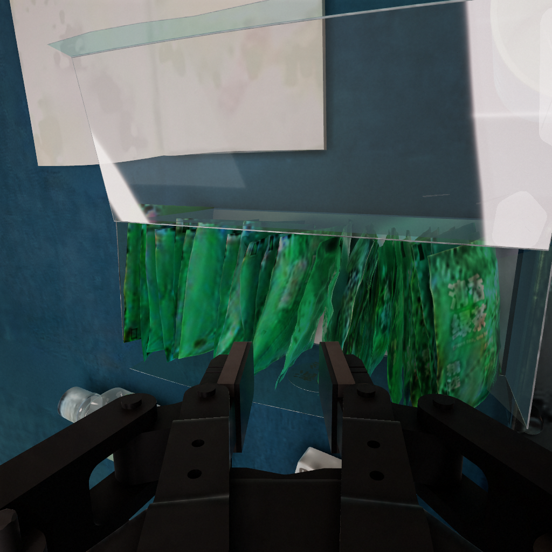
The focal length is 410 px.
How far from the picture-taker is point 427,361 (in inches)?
8.81

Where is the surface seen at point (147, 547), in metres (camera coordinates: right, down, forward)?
(-0.017, 0.036, 0.055)

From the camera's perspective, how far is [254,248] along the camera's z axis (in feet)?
0.794

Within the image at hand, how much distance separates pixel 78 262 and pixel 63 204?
0.059 meters

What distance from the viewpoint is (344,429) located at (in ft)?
0.279

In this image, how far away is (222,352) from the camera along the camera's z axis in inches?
10.76

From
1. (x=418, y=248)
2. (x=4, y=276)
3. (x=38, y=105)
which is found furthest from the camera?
(x=4, y=276)

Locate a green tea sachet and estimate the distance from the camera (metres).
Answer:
(338,289), 0.239 metres

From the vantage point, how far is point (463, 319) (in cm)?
21.3

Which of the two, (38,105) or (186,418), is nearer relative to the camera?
(186,418)

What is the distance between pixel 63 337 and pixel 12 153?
0.197 meters

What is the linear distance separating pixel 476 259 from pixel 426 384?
7.2cm

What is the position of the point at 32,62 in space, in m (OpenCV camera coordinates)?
(-0.225, -0.197, 0.383)

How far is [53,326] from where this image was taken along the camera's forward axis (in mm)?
456

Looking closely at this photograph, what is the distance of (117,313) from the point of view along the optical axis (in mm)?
413

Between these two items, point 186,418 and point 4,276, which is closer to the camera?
point 186,418

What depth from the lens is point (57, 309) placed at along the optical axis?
17.61 inches

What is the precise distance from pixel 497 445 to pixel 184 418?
7.0cm
